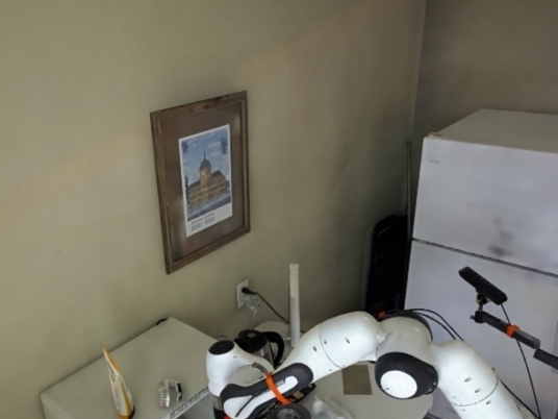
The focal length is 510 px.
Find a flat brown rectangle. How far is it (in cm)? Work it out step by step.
Pixel: (359, 375)
Opposite edges: (342, 381), (369, 379)
Size in the image = √((369 - 342)² + (381 - 379)²) = 27 px
Real size ≈ 10.6 cm
Depth = focal length · real size / size in the image = 510 · 10.6 / 27 = 200.2 cm
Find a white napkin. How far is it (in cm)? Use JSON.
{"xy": [333, 413], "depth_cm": 173.1}
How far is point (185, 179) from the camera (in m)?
1.780
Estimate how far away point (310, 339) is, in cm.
115.6
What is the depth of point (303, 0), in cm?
203.5
